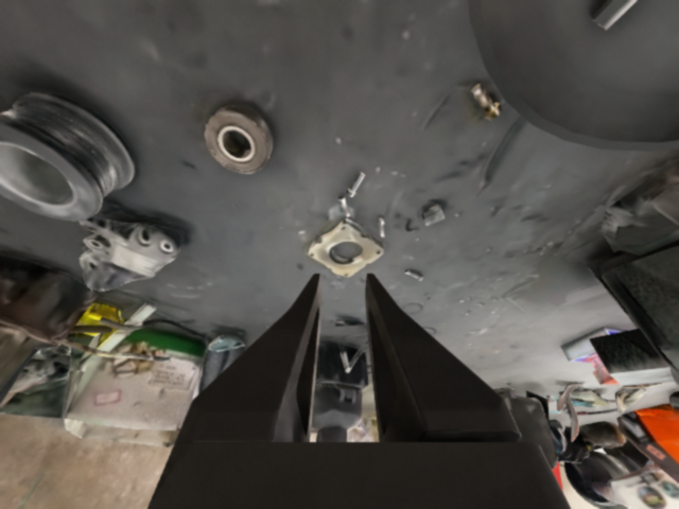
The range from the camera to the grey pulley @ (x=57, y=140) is 12.6cm.
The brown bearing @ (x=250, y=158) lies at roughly 14.9cm from the camera.
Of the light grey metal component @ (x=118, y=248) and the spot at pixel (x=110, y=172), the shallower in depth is the spot at pixel (x=110, y=172).
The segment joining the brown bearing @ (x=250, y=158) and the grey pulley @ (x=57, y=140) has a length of 8.9cm.
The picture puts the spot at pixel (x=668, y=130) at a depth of 7.9cm.
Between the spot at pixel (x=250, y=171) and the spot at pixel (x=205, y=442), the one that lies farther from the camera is the spot at pixel (x=250, y=171).
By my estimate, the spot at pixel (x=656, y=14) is 7.0cm from the camera.
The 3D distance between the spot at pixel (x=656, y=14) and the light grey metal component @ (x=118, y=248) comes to 28.6cm.
